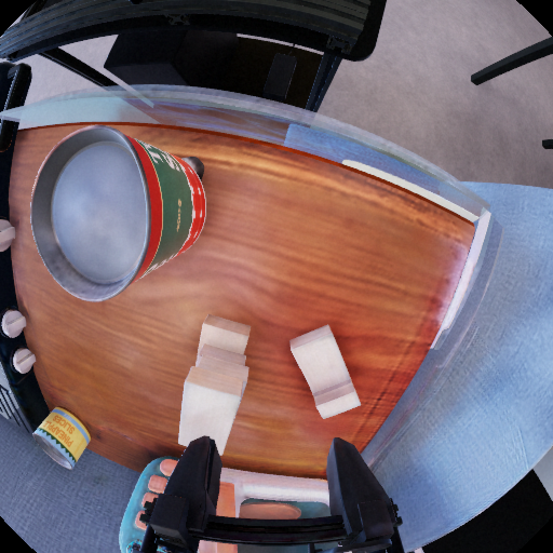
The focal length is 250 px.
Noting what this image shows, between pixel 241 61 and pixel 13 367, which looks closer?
pixel 13 367

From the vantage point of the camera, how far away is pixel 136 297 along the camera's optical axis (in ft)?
0.54

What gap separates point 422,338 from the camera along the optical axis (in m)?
0.17

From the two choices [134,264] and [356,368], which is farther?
[356,368]

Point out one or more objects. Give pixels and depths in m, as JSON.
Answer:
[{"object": "wooden block", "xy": [334, 392], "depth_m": 0.161}, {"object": "yellow pineapple can", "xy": [66, 443], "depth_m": 0.172}, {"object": "rectangular block", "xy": [232, 334], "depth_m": 0.156}]

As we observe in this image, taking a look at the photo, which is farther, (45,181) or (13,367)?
(13,367)

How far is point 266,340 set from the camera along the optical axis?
0.570ft

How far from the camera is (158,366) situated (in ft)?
0.60

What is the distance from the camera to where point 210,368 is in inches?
5.19

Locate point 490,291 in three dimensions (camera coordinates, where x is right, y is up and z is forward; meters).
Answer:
(0.282, -0.019, 0.248)

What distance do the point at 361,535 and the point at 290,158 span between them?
7.32 inches

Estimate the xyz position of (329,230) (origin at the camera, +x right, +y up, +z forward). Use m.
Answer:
(0.033, 0.028, 0.152)

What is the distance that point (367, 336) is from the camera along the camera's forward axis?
173 mm

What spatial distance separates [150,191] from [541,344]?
36.1 cm

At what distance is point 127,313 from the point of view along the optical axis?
168 millimetres

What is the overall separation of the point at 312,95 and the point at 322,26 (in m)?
0.19

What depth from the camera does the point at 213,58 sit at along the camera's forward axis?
1.358 ft

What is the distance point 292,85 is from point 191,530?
2.590 ft
